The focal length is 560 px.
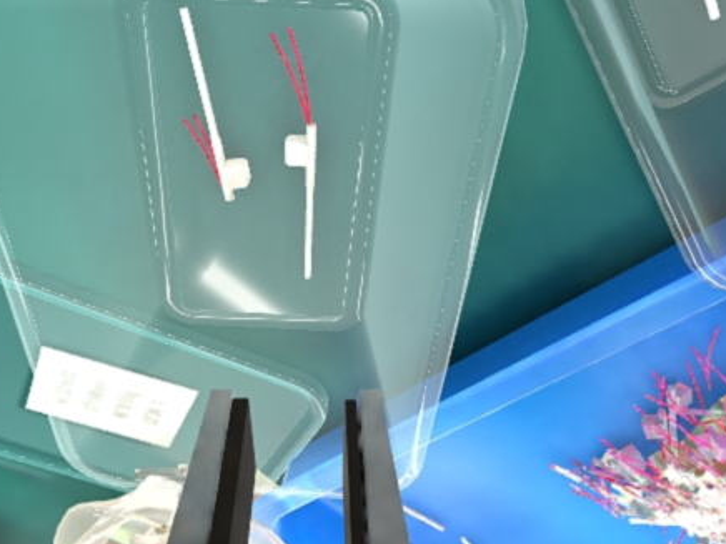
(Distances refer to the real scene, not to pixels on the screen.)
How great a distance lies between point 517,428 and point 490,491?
0.051 meters

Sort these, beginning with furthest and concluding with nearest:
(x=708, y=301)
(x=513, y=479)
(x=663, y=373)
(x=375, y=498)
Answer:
(x=513, y=479) → (x=663, y=373) → (x=708, y=301) → (x=375, y=498)

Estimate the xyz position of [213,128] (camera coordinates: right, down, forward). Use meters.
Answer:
(-0.046, -0.045, 0.169)

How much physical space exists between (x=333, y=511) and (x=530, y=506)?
103mm

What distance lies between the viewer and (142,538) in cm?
29.6

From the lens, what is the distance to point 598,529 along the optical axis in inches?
12.88

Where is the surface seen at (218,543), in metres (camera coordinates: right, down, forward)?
(-0.021, 0.040, 0.085)

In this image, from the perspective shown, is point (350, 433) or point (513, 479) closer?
point (350, 433)

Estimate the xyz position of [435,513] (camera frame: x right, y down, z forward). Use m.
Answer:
(0.037, 0.127, 0.314)

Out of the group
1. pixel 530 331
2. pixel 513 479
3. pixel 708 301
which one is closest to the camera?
pixel 708 301

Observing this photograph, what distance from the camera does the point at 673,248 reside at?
20.9 cm

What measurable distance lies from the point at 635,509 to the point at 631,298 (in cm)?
14.2

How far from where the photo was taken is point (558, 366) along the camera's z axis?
0.197 meters

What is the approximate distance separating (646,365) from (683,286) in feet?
0.268

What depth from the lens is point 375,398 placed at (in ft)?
0.349

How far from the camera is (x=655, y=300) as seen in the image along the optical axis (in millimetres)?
181

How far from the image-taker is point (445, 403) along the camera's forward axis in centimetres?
21.0

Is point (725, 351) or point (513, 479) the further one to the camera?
point (513, 479)

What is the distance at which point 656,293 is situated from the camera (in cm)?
18.1

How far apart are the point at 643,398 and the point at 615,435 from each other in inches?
1.02

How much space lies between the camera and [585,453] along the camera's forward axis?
285 millimetres

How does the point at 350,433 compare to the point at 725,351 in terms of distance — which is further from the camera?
the point at 725,351

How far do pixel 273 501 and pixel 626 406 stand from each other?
0.159 meters
